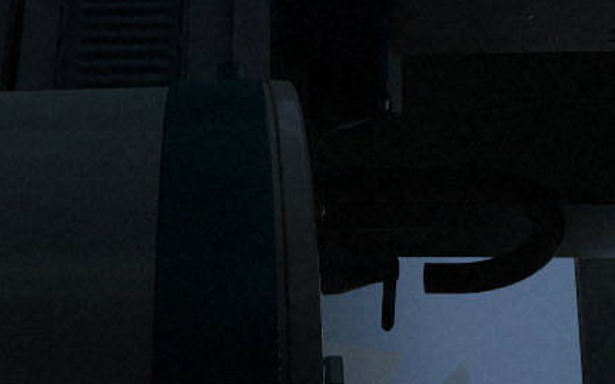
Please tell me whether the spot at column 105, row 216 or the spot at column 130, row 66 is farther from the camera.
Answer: spot at column 130, row 66
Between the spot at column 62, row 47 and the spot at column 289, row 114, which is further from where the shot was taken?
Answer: spot at column 62, row 47
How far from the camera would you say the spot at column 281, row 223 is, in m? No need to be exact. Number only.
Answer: 0.13
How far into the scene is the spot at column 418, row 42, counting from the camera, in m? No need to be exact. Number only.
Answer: 0.67
